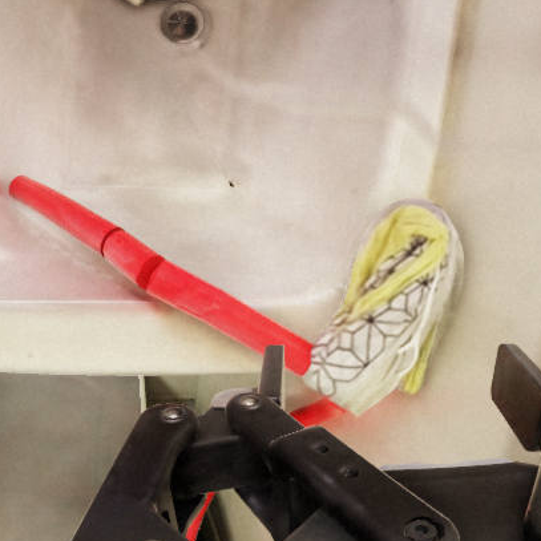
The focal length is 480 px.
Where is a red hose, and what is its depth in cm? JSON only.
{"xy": [200, 301], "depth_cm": 24.2}
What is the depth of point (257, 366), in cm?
29.2
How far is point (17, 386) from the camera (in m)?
0.836
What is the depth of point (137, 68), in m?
0.425
